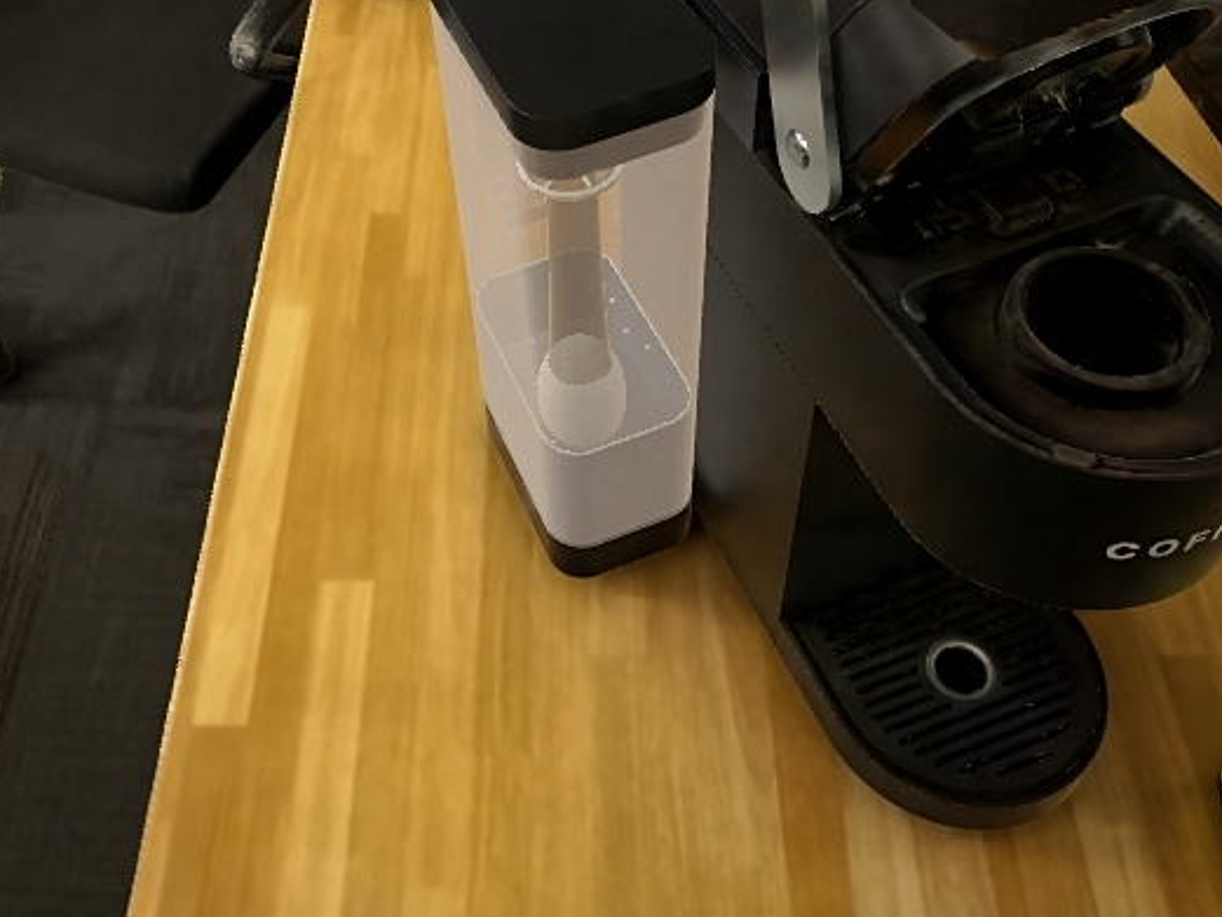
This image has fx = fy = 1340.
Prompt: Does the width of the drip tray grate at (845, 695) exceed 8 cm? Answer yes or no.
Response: yes

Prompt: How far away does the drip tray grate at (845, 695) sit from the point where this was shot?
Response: approx. 58.4 cm

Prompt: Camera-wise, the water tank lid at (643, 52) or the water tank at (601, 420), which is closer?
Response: the water tank lid

